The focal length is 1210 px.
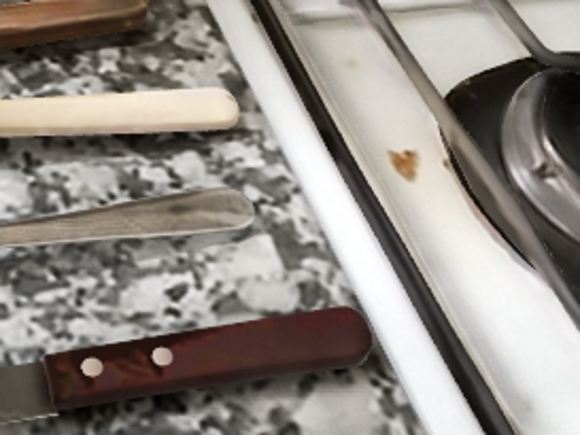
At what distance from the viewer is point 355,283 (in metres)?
0.394

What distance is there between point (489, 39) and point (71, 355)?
10.57 inches

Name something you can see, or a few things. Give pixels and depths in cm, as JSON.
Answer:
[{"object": "stove grate", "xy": [468, 378], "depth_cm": 37.7}]

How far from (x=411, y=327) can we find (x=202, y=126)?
0.307 feet

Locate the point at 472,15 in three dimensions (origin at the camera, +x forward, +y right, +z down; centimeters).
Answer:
(53.2, 8.0, -8.9)

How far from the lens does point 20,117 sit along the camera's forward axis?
1.232ft

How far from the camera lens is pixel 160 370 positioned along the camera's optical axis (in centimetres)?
33.3

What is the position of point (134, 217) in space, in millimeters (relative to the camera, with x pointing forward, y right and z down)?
(369, -48, 0)

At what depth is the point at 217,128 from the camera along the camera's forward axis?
404 mm

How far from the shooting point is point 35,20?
0.409 metres

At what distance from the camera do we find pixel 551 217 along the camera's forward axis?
443 mm

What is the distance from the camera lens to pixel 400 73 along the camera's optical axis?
498 millimetres

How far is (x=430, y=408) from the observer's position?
1.214 feet
